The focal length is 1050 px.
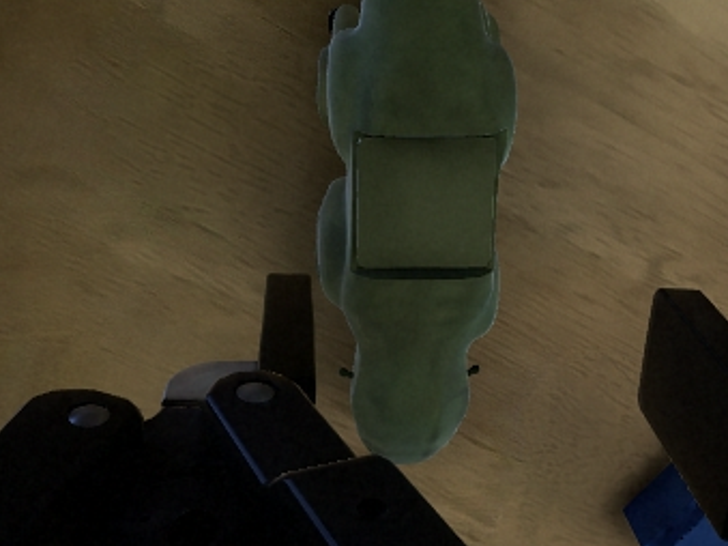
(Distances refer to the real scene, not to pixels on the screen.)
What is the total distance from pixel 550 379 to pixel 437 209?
96 millimetres

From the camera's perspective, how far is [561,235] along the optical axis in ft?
0.952

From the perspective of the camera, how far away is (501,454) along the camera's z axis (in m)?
0.315

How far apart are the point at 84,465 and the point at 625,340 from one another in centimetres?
22.3

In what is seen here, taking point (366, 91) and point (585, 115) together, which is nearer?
point (366, 91)

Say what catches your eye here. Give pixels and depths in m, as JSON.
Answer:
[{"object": "green dinosaur toy", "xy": [454, 76], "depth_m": 0.218}]

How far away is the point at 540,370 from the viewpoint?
305 mm

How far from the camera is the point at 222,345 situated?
29.6cm

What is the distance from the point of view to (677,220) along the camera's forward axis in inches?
11.44

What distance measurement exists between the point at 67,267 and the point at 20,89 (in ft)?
0.165

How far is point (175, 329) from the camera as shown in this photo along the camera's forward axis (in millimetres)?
293

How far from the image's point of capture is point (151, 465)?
116 millimetres

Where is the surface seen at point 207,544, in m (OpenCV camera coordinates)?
(-0.018, 0.031, 0.120)

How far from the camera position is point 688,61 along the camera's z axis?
0.274 metres

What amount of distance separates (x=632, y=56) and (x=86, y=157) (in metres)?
0.145

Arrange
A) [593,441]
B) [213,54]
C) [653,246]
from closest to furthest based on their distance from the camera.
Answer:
[213,54]
[653,246]
[593,441]

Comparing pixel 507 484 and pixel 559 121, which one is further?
pixel 507 484

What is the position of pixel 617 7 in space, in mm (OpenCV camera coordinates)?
(65, -68, 268)
